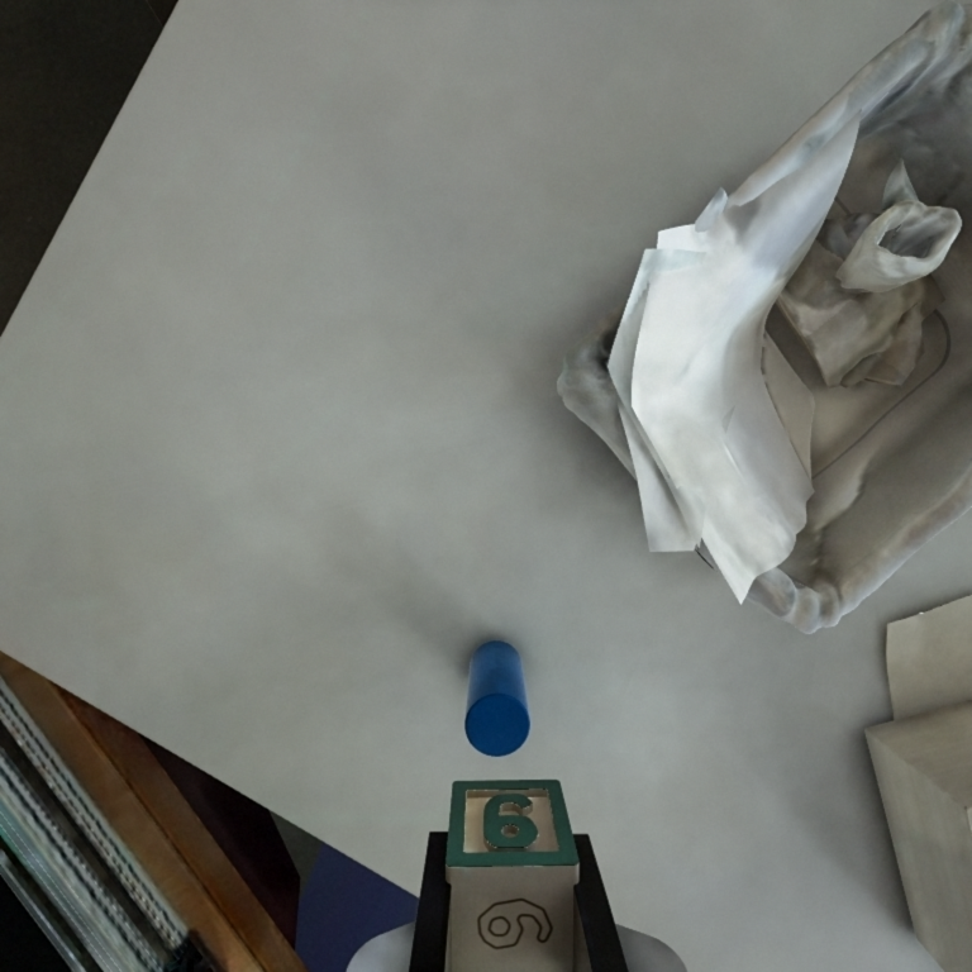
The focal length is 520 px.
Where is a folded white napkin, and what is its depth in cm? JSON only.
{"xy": [685, 361], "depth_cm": 18.9}
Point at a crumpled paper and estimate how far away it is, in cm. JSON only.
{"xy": [838, 294], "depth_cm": 22.8}
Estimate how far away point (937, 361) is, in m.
0.257
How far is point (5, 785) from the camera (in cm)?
28.2
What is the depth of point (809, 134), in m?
0.176
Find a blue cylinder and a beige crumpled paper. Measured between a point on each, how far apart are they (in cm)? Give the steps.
Blue cylinder: at (509, 713), depth ≈ 22.7 cm
Beige crumpled paper: at (909, 333), depth ≈ 23.8 cm
Gap across the image ≈ 24.9 cm
Depth gap = 23.8 − 22.7 = 1.1 cm
Distance = √(gap across the image² + depth gap²) = √(24.9² + 1.1²) = 24.9 cm
